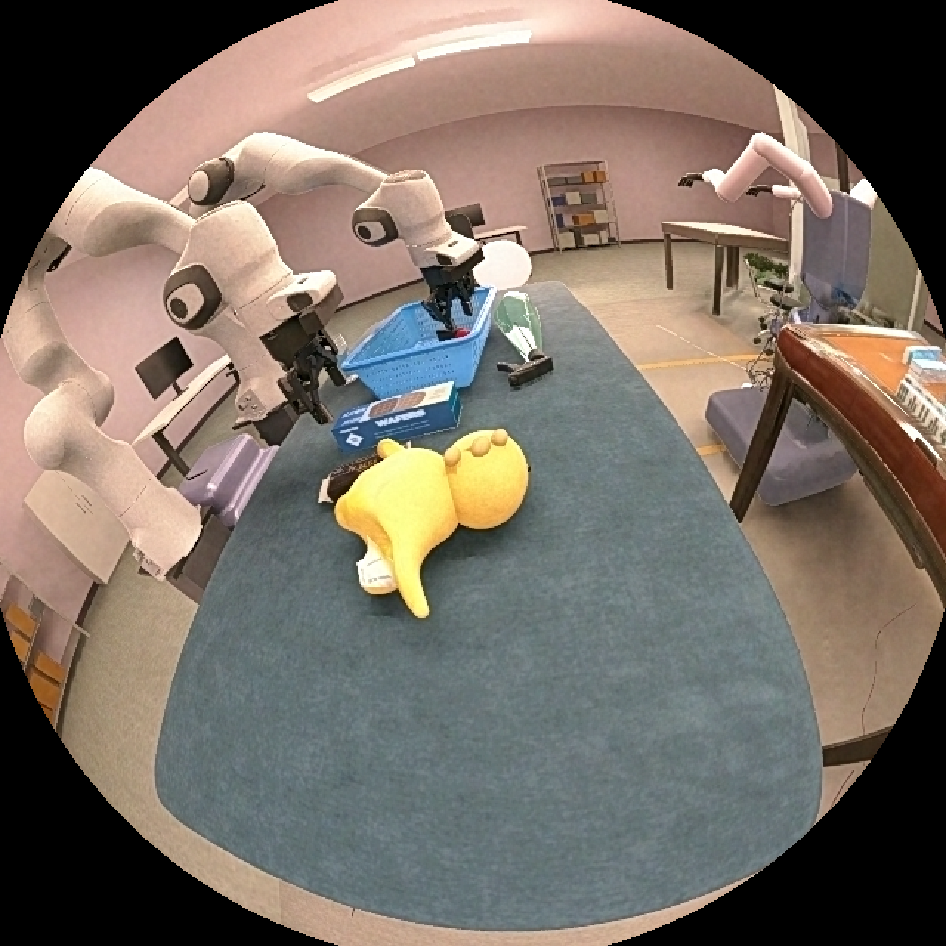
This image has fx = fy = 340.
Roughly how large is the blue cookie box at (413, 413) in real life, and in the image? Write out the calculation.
Real span ≈ 20.8 cm
Edge pixels: (333, 434), (461, 402)
Span in pixels = sqrt((461 - 333)^2 + (434 - 402)^2) = 132 px
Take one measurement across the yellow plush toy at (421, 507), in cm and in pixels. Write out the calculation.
Real span ≈ 18.4 cm
Edge pixels: (359, 580), (488, 430)
Span in pixels = sqrt((488 - 359)^2 + (580 - 430)^2) = 198 px
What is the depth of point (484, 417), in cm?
49.7
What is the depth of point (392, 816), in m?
0.159
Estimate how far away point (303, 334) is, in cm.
36.8
